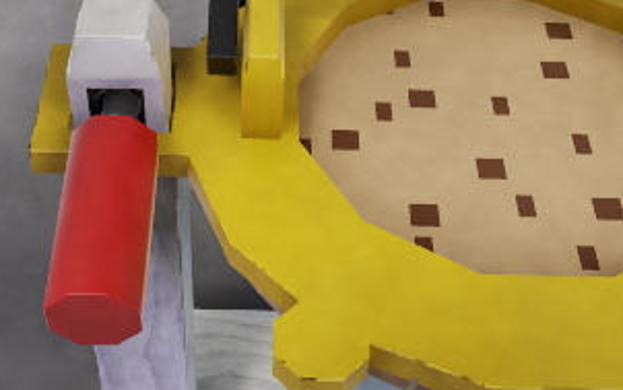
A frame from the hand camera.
> Can you tell how far the ring at x=564, y=351 is from the camera?
The depth is 15.8 centimeters.
> Depth reading at the red cylinder at x=83, y=263?
It's 15.2 centimeters away.
> Give the depth of the surface at x=516, y=271 relative to the camera.
Maybe 17.5 centimeters.
